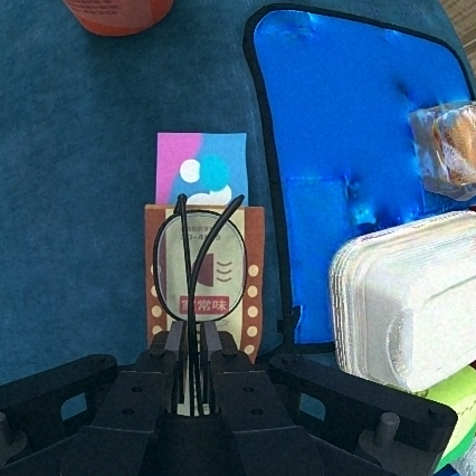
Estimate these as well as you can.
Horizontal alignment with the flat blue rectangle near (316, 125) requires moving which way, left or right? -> right
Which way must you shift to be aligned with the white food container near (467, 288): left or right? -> right
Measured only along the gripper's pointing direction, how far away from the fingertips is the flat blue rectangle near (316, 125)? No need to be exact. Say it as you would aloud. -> nine centimetres
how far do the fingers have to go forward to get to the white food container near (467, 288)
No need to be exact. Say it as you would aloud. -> two centimetres
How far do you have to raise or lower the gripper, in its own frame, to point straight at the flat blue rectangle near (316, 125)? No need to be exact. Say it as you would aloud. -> up: fourteen centimetres
